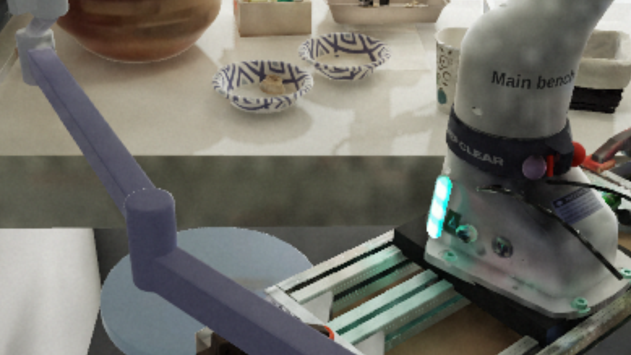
Measure how much further back the spot at (276, 273) is relative to the spot at (534, 46). (Unit: m)

about 0.73m

Measure how much further back the spot at (59, 331) is relative to the spot at (289, 171). (Unit: m)

about 0.48m

Measure how much further back the spot at (158, 128) is relative to the spot at (618, 255). (Unit: m)

about 0.36m

Measure how much further back the beige box @ (273, 25) is relative to the spot at (292, 102). (Unit: m)

about 0.24m

What distance separates the patterned paper bowl @ (349, 47) from the camera in m?

about 1.43m

How much is the distance from the beige box @ (273, 25) to the patterned paper bowl @ (349, 47) in m?

about 0.16m

Please give distance of the spot at (289, 171) from the spot at (618, 255). (Unit: m)

about 0.47m

